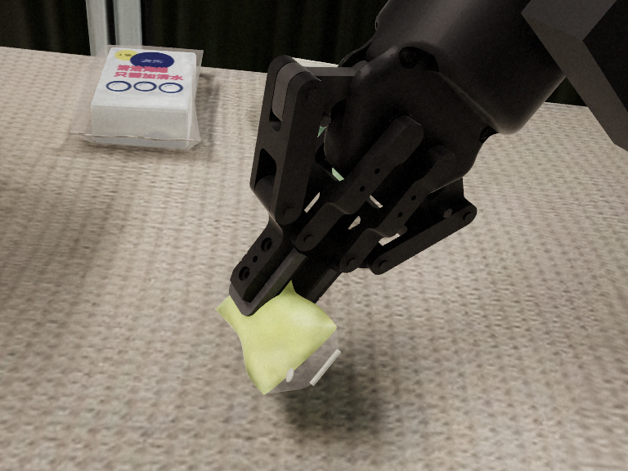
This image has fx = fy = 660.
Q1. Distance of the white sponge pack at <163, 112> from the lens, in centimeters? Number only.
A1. 46.7

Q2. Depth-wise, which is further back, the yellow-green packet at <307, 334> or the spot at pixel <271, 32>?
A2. spot at pixel <271, 32>

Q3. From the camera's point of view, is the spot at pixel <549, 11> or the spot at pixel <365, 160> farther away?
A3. spot at pixel <365, 160>

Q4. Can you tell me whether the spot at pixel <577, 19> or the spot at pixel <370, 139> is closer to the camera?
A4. spot at pixel <577, 19>

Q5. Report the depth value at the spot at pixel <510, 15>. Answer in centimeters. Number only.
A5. 22.9

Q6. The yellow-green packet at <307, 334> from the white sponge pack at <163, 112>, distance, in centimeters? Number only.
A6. 26.0

